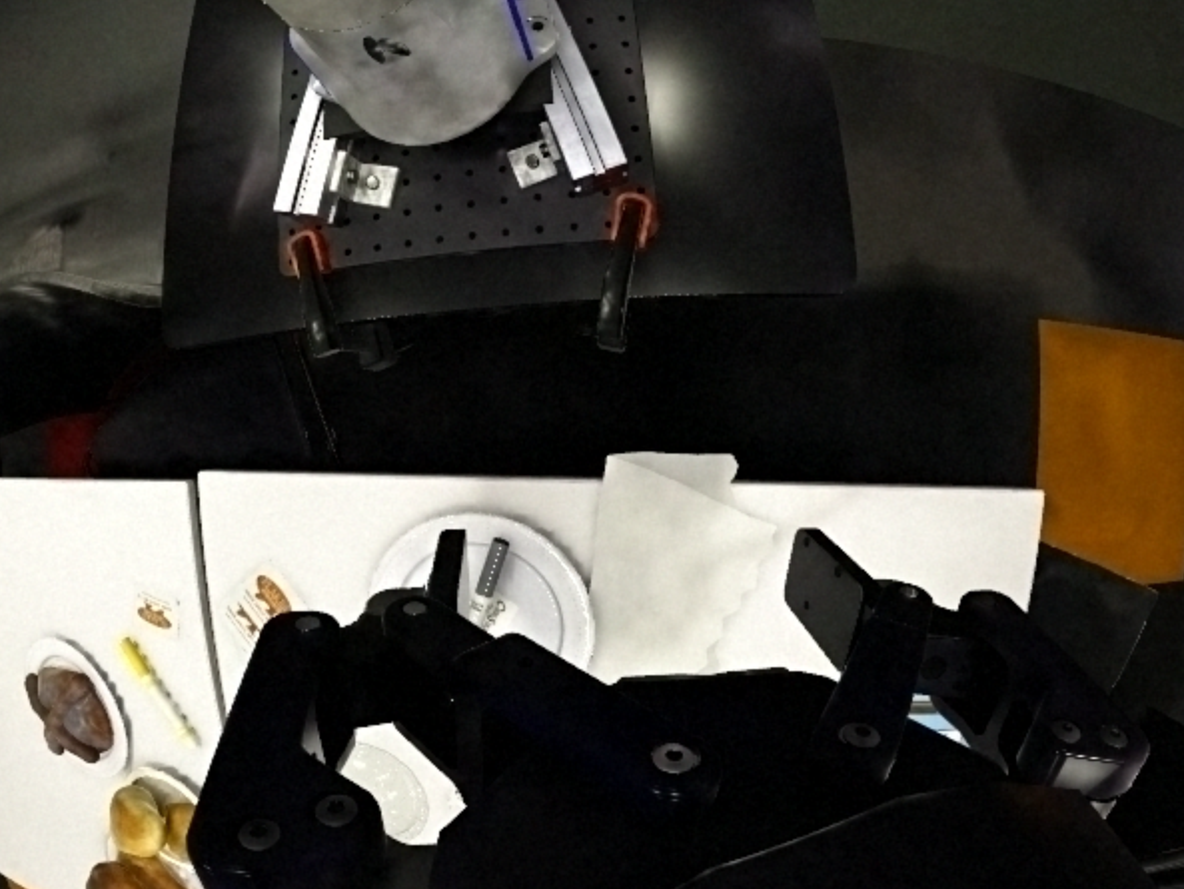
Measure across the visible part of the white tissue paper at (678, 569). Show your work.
True span ≈ 13.0 cm
Endpoints: (593, 567), (758, 571)
Apparent span = √((758 − 593)² + (571 − 567)²) = 165 px
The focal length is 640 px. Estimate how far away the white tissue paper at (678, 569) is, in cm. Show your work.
Depth = focal length × true span ÷ apparent span = 640 × 13.0 ÷ 165 = 50.4 cm
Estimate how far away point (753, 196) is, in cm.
42.5
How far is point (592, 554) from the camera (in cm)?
49.0
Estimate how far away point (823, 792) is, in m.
0.07
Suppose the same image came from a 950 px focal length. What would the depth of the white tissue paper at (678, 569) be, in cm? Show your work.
Depth = focal length × true span ÷ apparent span = 950 × 13.0 ÷ 165 = 74.8 cm
